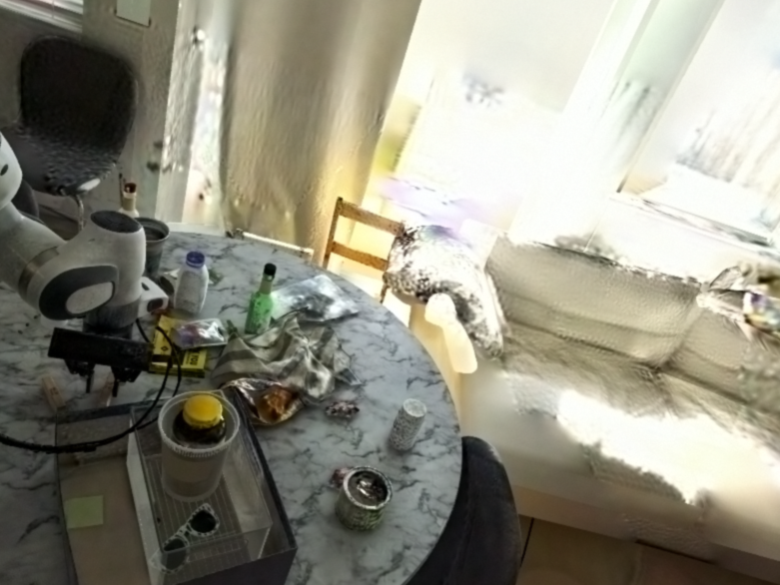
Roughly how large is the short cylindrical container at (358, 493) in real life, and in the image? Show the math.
Real span ≈ 10.5 cm
Edges: (348, 528), (376, 469)
Span in the image = √((376 - 348)² + (528 - 469)²) = 65 px
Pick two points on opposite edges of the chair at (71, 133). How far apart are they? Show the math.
Real span ≈ 40.7 cm
Edges: (9, 124), (125, 141)
Span in the image = √((125 - 9)² + (141 - 124)²) = 117 px
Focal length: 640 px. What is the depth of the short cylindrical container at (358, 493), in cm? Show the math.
Depth = focal length × real span / span in the image = 640 × 10.5 / 65 = 103.4 cm
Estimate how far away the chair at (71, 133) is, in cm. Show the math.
Depth = focal length × real span / span in the image = 640 × 40.7 / 117 = 222.6 cm
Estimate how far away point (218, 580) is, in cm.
83.1
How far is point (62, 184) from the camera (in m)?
2.125
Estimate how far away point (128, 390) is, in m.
1.154
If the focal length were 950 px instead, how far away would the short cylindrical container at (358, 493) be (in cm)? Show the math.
Depth = focal length × real span / span in the image = 950 × 10.5 / 65 = 153.5 cm
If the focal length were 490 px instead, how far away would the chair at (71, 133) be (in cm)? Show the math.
Depth = focal length × real span / span in the image = 490 × 40.7 / 117 = 170.5 cm
